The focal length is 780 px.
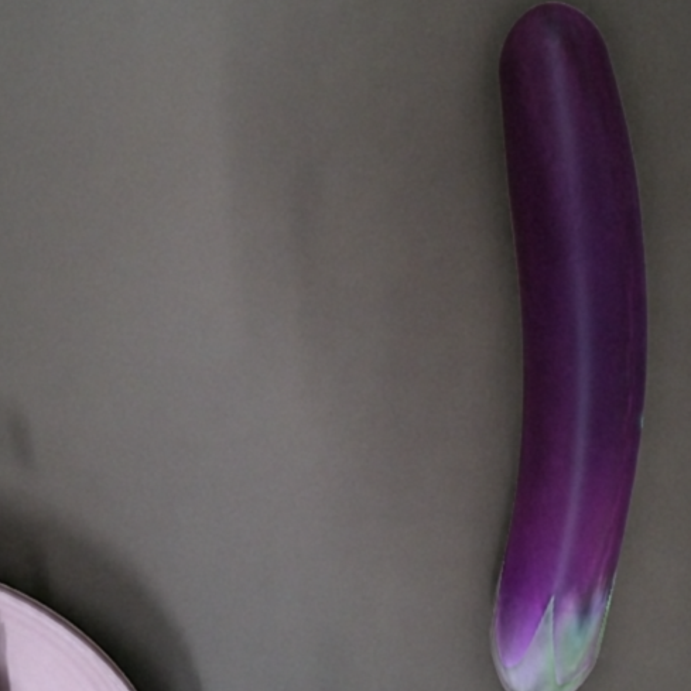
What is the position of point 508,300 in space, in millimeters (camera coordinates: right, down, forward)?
(56, -16, 266)

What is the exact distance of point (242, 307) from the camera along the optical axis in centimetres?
26.7

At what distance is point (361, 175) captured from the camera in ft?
0.84

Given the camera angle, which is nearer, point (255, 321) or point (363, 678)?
point (255, 321)

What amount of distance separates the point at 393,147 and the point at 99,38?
100mm

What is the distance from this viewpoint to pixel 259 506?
0.922 ft

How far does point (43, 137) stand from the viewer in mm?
256

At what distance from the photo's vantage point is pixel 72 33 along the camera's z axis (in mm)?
249

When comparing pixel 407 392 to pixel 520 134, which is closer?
pixel 520 134

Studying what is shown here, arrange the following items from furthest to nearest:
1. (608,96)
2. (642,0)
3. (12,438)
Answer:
(12,438), (642,0), (608,96)

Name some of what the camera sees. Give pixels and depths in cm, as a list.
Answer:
- purple eggplant [554,515]: 24.3 cm

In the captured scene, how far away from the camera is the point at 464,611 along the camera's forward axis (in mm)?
289

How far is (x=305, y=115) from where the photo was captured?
0.833 ft

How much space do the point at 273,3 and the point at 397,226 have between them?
0.08 metres

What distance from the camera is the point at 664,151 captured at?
0.838 ft

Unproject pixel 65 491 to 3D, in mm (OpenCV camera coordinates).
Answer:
(-98, 51, 280)

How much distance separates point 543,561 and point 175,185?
0.556ft
